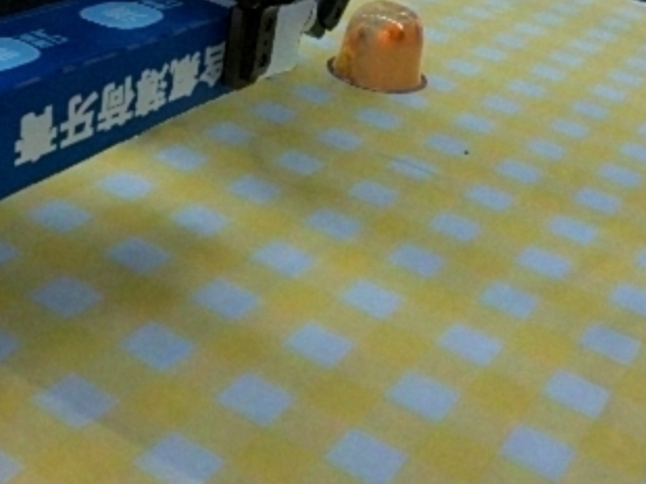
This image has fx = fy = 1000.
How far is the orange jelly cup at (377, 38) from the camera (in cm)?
79.1
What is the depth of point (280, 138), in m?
0.674
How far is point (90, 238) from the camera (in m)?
0.529
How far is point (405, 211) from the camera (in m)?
0.609
